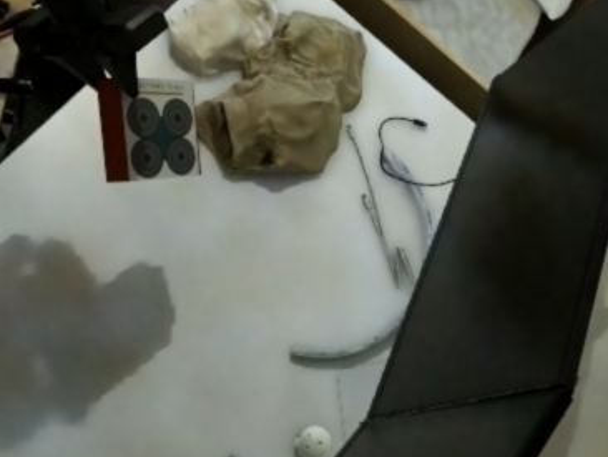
Q: how far away is the monitor at (547, 140) from the camera in this shot
Measure in cm.
A: 88 cm
Q: What's the camera's distance to pixel (442, 324), in cm?
A: 87 cm
Q: What distance is the crumpled brown cloth at (323, 58) from the camera at, in cm?
A: 129 cm
Q: Please compute the straight-line distance between the crumpled brown cloth at (323, 58) and the monitor at (547, 140). Measure in cm.
A: 52 cm
